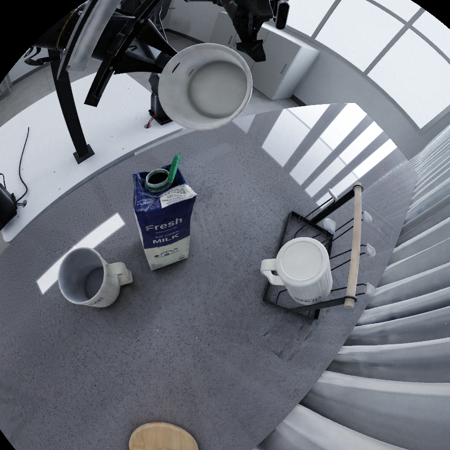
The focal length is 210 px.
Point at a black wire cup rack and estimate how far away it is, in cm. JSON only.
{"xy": [356, 241], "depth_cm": 29.5}
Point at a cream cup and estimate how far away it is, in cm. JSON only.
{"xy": [77, 265], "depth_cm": 25.6}
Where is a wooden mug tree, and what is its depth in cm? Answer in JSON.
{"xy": [153, 447], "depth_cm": 23.3}
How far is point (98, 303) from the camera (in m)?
0.253
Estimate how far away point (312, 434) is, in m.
0.243
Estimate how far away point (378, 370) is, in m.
0.344
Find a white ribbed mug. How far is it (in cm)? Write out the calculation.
Position in the image: (298, 267)
Edges: (285, 286), (327, 254)
Size in the image = sqrt((327 - 285)^2 + (286 - 254)^2) = 53 px
True size: about 7.3 cm
Depth = focal length * true size / size in the image = 210 * 7.3 / 53 = 28.9 cm
